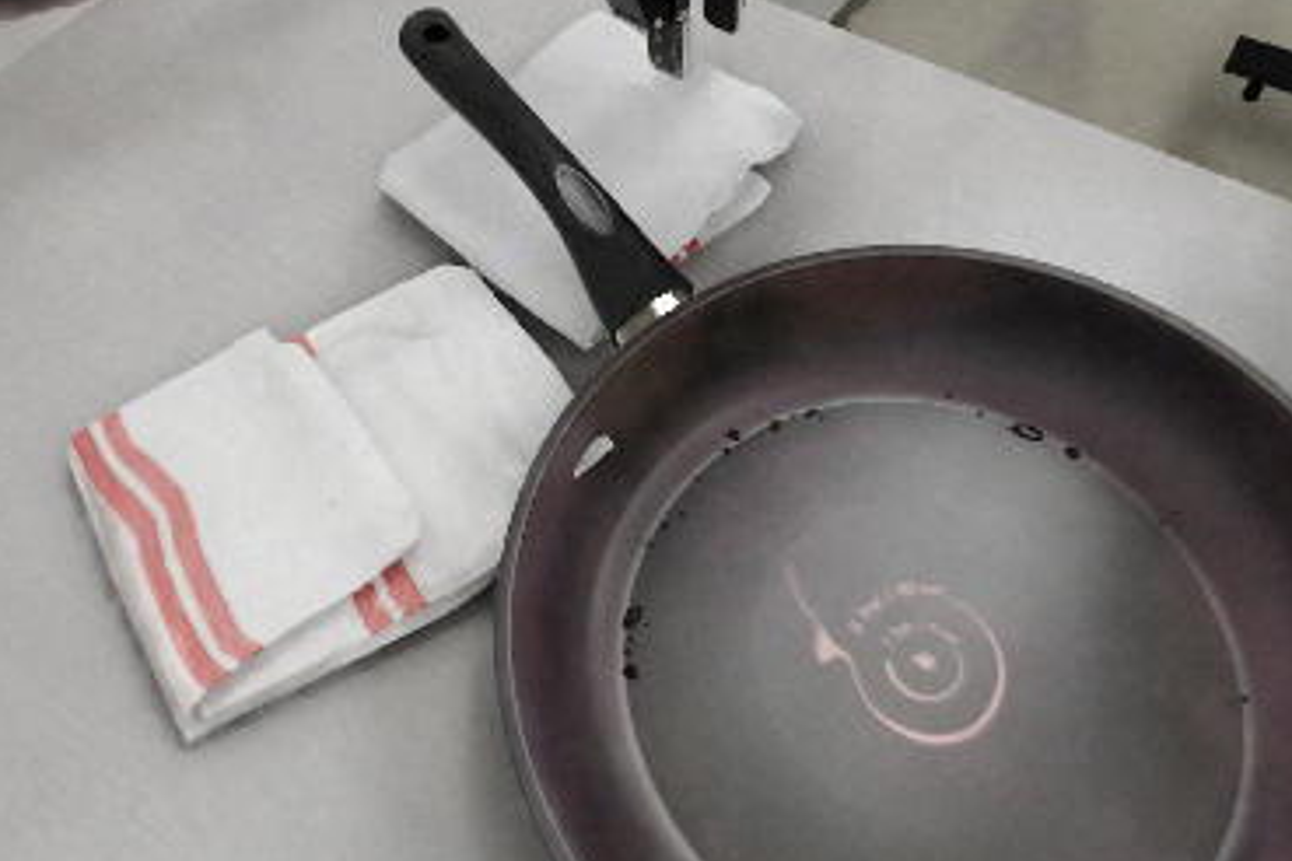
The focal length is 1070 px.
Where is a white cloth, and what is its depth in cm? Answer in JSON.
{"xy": [250, 593], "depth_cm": 41.3}
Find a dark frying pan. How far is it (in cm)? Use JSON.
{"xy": [1171, 698], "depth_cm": 39.2}
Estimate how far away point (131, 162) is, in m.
0.586
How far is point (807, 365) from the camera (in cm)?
47.2
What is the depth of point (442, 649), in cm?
42.4
